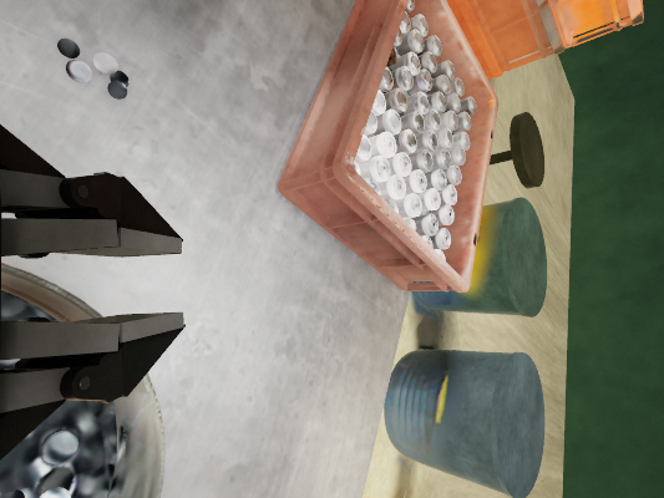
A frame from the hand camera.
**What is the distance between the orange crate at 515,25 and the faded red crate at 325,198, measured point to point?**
52.6 cm

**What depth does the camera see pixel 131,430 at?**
23.3 cm

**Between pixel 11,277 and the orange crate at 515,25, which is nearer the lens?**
pixel 11,277

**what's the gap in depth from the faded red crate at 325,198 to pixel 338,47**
9.0 cm

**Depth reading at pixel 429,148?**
60.5 cm

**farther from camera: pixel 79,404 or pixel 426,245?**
pixel 426,245

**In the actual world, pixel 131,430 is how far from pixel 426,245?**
37.9 cm

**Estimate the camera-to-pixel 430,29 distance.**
64.8 cm

